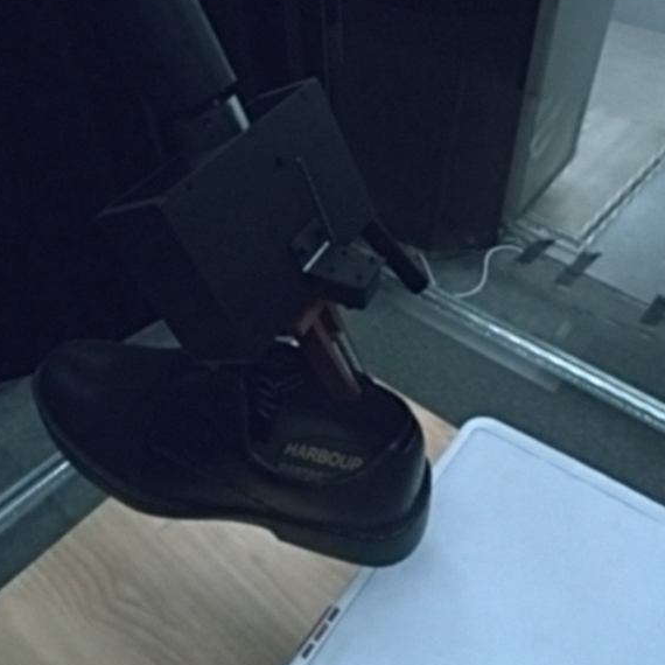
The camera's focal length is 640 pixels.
(1) Please report the distance between the lens and the spot at column 431, row 159.
Solution: approx. 1.8 m
(2) quick check: the spot at column 23, row 431 or the black shoe located at column 268, row 448 closer to cam?
Solution: the black shoe located at column 268, row 448
(3) camera to the spot at column 617, row 608 distance pls
Solution: approx. 0.4 m
(4) Of the spot at column 26, row 43 and the spot at column 595, row 399, which sits deeper in the scene?
Solution: the spot at column 595, row 399
(5) Kindly provide the distance between the black shoe located at column 268, row 448 and the spot at column 431, row 159.
Solution: approx. 1.5 m
(6) Does the spot at column 394, row 503 sit beyond the 0.5 m mark from the camera? Reply YES or NO.
Solution: NO
(7) How far off is the spot at column 103, row 328 from whoever took this picture?
Solution: approx. 1.7 m
(8) What is the Euclidean distance between the spot at column 103, row 328 and the spot at column 26, row 43?
Solution: approx. 0.7 m
